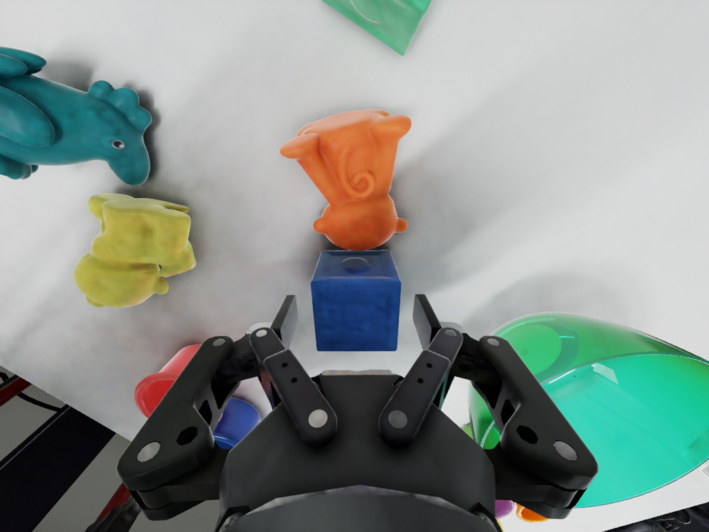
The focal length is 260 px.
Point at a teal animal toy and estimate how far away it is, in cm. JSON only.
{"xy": [117, 127], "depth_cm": 14.5}
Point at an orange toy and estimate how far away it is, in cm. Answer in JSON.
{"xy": [331, 158], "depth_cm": 13.7}
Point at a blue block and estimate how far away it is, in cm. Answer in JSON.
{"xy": [347, 309], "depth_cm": 15.9}
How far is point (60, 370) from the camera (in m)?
0.255
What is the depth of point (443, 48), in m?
0.149
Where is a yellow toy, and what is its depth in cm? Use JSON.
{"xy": [161, 225], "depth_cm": 16.2}
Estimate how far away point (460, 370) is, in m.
0.125
